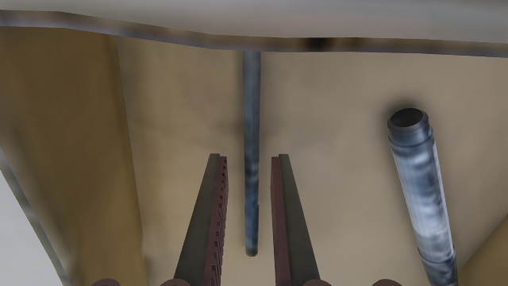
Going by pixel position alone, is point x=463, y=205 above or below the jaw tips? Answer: Point x=463, y=205 appears below the jaw tips in the 2D image.
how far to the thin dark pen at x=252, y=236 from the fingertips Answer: Roughly 6.7 centimeters.
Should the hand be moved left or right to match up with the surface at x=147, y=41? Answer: Looks like left.
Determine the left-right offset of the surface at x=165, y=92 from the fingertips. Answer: My estimate is 3.8 centimeters to the left.
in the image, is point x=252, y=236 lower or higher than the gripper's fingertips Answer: In the image, point x=252, y=236 appears lower than the gripper's fingertips.
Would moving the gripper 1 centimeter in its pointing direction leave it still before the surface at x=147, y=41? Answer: yes
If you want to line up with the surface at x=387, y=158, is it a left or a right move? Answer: It's right for the surface at x=387, y=158.
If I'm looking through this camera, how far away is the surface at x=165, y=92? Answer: About 14.6 centimeters from the camera.
